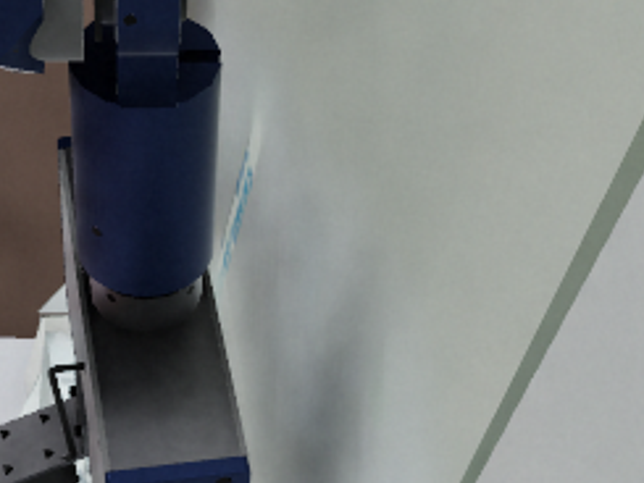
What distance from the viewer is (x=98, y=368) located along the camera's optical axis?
515 millimetres

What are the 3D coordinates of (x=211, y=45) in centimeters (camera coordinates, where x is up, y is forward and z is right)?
(5.6, 47.4, -3.2)

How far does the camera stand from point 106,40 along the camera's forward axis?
18.60 inches

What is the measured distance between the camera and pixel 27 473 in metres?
0.579

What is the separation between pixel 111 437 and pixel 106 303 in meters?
0.048

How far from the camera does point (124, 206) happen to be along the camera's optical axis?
0.482 metres

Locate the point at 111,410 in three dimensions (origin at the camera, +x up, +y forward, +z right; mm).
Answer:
(-52, 504, -65)

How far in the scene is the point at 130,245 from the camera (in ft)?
1.619

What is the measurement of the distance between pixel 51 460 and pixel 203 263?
0.112m

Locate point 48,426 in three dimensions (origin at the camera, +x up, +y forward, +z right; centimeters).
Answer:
(-6.7, 58.9, -9.8)

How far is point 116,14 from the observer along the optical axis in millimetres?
426

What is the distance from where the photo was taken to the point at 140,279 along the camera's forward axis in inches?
19.85

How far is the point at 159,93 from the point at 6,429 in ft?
0.622

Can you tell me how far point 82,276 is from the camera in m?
0.542

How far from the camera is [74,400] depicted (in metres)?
0.592
